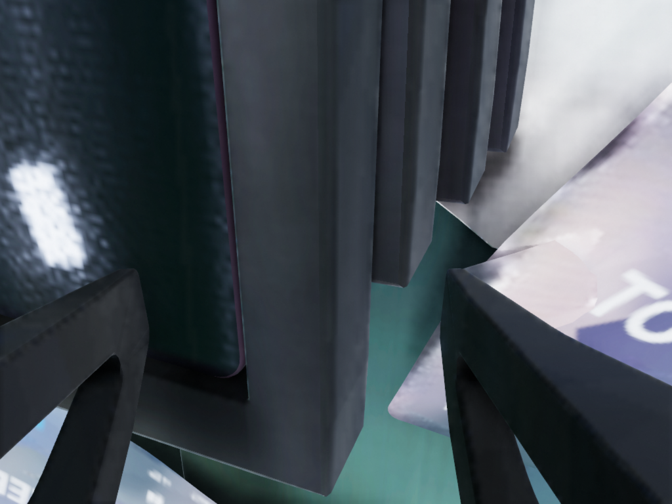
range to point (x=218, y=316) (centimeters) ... 13.0
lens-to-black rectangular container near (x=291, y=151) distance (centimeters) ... 10.1
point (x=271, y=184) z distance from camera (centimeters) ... 10.5
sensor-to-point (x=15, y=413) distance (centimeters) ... 6.8
